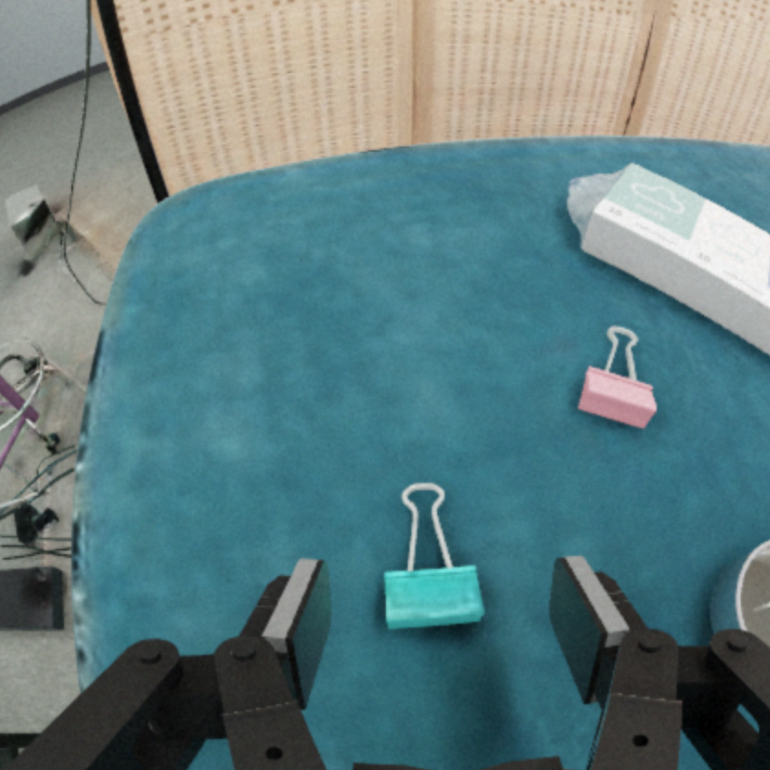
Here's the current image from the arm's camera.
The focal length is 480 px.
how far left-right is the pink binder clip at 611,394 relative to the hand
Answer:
right 7 cm
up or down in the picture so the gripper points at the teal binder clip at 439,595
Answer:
down
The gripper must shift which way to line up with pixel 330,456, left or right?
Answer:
left
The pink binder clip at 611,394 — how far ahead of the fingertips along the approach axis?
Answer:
roughly 8 cm
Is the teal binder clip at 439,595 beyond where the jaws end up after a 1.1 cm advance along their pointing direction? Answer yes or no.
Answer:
yes
